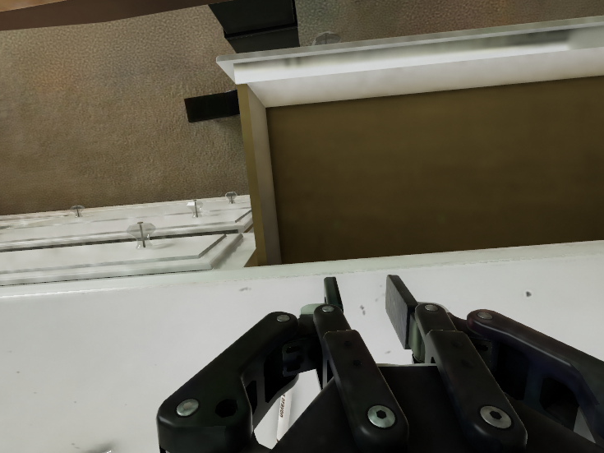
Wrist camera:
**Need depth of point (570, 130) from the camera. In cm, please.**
The depth is 40.8cm.

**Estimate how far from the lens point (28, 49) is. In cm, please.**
100.1cm or so.

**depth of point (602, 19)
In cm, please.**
Somewhere near 26.3cm.

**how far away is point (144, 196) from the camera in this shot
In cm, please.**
About 108.4cm.

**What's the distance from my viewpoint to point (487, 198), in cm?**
Around 42.8cm.

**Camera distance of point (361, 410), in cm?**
That's 7.0cm.

